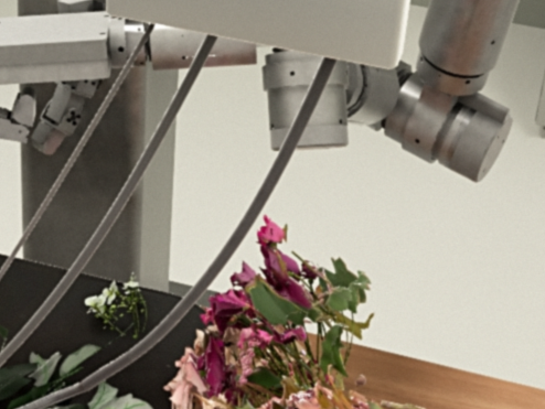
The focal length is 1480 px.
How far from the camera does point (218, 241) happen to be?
9.254ft

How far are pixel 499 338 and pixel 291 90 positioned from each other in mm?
1532

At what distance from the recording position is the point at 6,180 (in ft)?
9.613

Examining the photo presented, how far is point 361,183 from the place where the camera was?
301.6 cm

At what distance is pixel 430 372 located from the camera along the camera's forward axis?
145.8 centimetres

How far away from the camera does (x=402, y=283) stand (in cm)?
276.1

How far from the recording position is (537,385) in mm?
2565

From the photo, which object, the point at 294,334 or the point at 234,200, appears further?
the point at 234,200

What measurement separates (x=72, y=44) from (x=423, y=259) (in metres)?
1.716

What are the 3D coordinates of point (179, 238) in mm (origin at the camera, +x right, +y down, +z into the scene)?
(-178, 65, 2819)

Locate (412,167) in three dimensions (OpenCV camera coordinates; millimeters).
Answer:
(289, -78, 3079)

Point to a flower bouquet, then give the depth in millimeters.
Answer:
(354, 408), 1148 millimeters

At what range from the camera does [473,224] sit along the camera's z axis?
2.932 m

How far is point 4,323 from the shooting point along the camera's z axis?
57.39 inches

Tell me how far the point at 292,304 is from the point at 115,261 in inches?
14.66

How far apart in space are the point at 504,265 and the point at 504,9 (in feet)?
5.092
